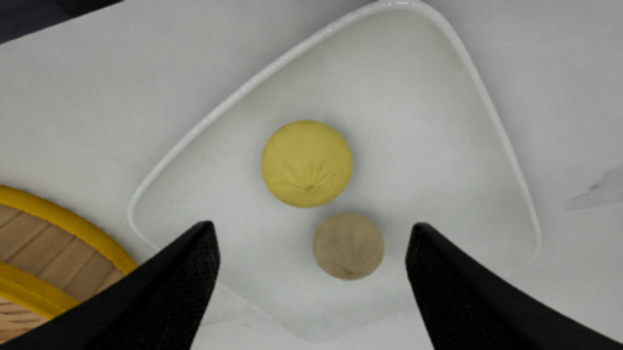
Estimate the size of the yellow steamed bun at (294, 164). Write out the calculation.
Real span ≈ 5.1 cm
Opposite edges: (260, 164), (352, 164)
Apparent span = 352 − 260 = 92 px
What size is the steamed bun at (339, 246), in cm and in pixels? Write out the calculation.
Real span ≈ 4.9 cm
Opposite edges: (313, 246), (384, 246)
Apparent span = 384 − 313 = 71 px
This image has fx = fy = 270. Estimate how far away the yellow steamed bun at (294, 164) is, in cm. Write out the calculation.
Distance = focal length × real span / apparent span = 270 × 5.1 / 92 = 15.0 cm
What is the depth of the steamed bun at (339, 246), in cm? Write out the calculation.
Distance = focal length × real span / apparent span = 270 × 4.9 / 71 = 18.6 cm
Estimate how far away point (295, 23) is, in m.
0.143
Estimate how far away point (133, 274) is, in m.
0.073
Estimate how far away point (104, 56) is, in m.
0.152
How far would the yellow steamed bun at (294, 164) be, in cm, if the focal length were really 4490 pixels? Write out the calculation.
Distance = focal length × real span / apparent span = 4490 × 5.1 / 92 = 248.9 cm
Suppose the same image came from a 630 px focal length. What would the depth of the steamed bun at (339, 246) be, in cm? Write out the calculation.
Distance = focal length × real span / apparent span = 630 × 4.9 / 71 = 43.5 cm
